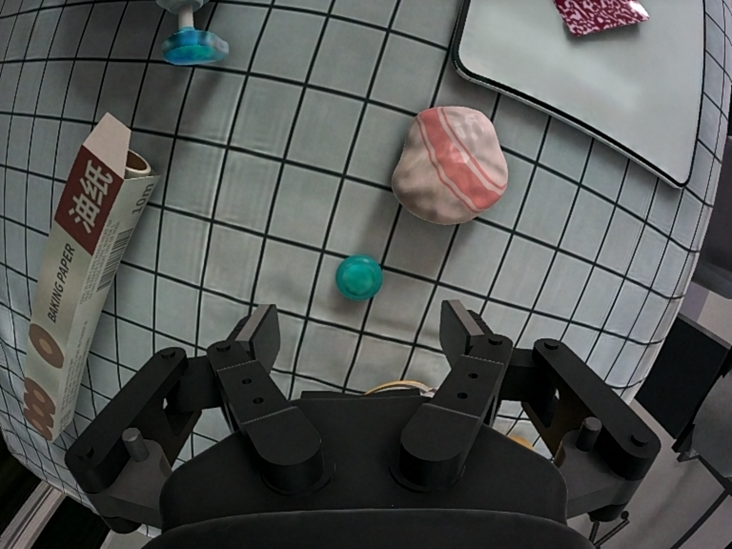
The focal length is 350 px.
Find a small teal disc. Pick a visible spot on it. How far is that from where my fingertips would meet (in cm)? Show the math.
Where the fingertips would meet: pixel (359, 321), depth ~ 15.4 cm
Small teal disc: pixel (362, 286), depth ~ 21.4 cm
Ahead = object depth - fingertip depth = 21.4 - 15.4 = 6.0 cm
Right of the fingertips ~ 0.1 cm
Down from the fingertips ~ -1.3 cm
Straight-line distance = sqrt(ahead**2 + right**2 + down**2) = sqrt(6.0**2 + 0.1**2 + (-1.3)**2) = 6.1 cm
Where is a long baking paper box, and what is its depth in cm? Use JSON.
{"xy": [67, 322], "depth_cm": 18.1}
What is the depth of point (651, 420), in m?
1.149
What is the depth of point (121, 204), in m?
0.169
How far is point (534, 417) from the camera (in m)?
0.099
